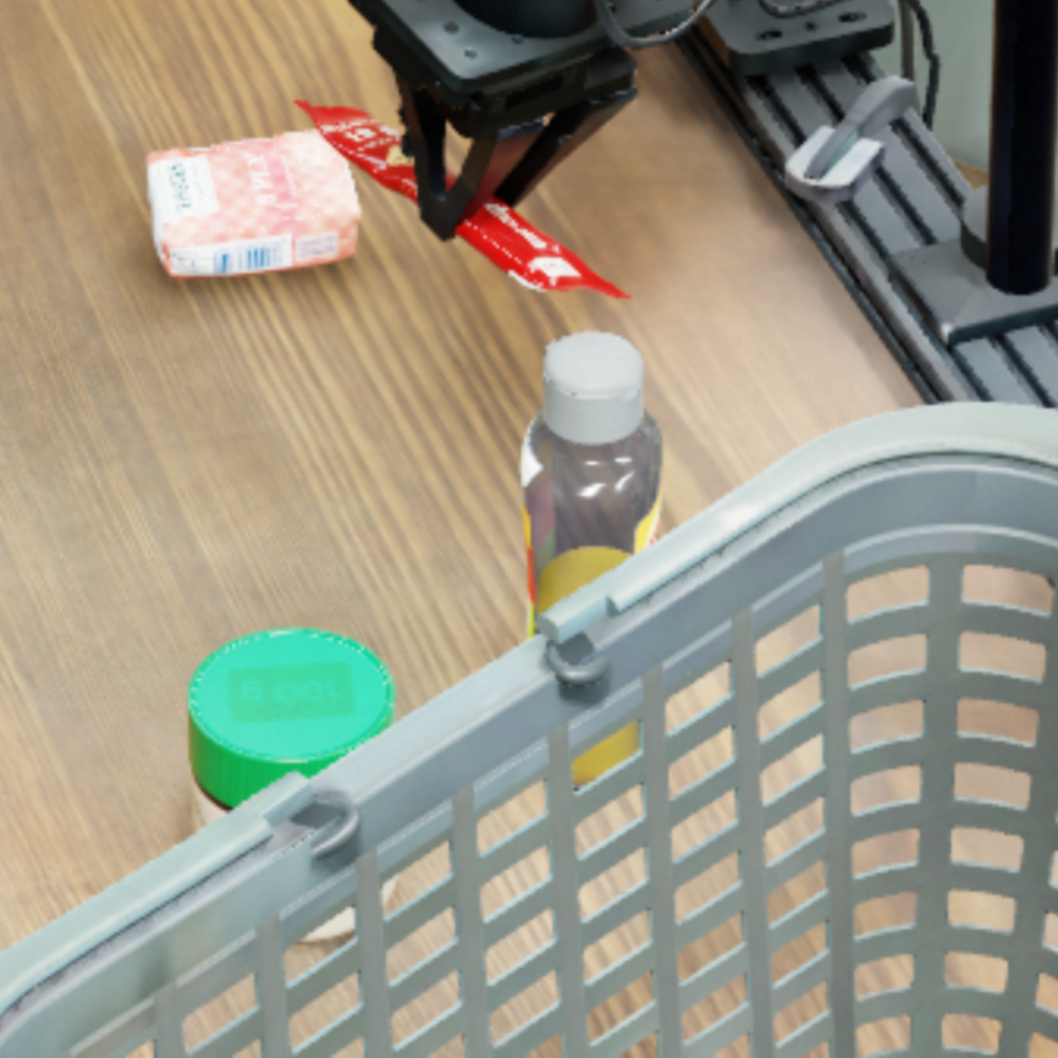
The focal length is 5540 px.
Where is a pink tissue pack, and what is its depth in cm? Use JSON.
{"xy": [277, 215], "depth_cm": 208.5}
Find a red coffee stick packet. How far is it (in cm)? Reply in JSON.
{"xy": [516, 240], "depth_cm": 187.8}
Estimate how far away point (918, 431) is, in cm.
155.8
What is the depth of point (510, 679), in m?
1.488
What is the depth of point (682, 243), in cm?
211.1
